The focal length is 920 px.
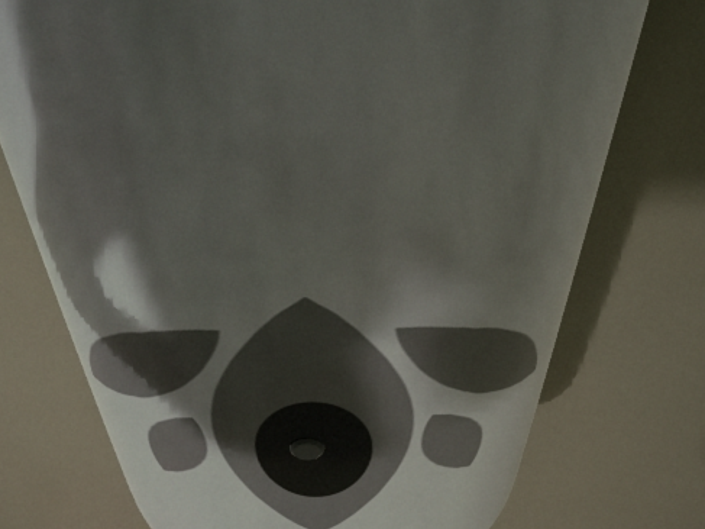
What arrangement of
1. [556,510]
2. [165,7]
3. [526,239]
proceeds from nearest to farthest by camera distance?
[165,7], [526,239], [556,510]

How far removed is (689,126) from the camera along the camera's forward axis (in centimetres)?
15.2

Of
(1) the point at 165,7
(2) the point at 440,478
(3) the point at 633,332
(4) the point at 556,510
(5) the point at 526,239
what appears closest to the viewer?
(1) the point at 165,7

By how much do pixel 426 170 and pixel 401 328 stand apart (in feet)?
0.073

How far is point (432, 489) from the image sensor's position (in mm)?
130

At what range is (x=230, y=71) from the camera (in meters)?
0.074

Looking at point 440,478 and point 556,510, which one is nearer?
point 440,478

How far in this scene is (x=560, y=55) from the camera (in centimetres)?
8.0

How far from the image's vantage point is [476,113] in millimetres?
80

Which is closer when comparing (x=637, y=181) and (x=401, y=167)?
(x=401, y=167)

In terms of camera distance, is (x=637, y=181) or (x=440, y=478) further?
(x=637, y=181)

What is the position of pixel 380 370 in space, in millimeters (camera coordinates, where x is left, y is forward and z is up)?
(-3, 104, -12)

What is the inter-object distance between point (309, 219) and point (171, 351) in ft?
0.092

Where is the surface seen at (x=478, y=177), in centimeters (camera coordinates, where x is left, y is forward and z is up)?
(-1.2, 8.6, 0.8)

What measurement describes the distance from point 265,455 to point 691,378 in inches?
4.51

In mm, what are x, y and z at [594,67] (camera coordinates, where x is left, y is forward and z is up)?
(-22, 85, 18)

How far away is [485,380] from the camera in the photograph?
114 mm

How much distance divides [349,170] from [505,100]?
0.015m

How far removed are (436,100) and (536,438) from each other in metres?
0.147

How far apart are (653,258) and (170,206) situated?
11.3cm

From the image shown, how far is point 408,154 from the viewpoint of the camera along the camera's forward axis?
0.081 meters

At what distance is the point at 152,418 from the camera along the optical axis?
118 millimetres

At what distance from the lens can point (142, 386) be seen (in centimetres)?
11.3
